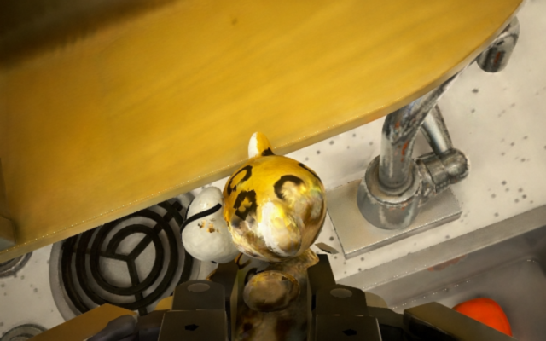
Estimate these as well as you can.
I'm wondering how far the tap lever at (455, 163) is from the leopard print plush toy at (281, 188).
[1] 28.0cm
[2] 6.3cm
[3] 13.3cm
[1]
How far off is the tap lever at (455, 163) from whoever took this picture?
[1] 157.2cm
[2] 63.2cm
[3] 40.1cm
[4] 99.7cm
[3]
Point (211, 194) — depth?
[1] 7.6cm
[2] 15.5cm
[2]
